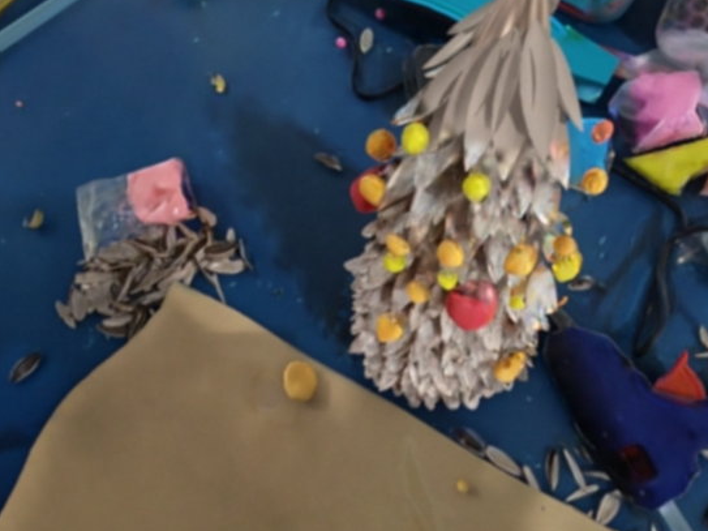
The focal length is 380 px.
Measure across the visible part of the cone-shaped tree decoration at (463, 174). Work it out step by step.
Physical size ≈ 5.3 cm
Opposite edges: (361, 174), (568, 176)
Size in the image = √((568 - 361)² + (176 - 174)²) = 207 px
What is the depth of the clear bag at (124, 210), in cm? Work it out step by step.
Physical size ≈ 8.1 cm
Opposite edges: (81, 224), (190, 190)
Size in the image = √((190 - 81)² + (224 - 190)²) = 114 px
Distance from the camera = focal length · physical size / size in the image = 380 · 8.1 / 114 = 27.0 cm
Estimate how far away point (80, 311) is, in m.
0.246
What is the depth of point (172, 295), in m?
0.244
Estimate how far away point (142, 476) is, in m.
0.218
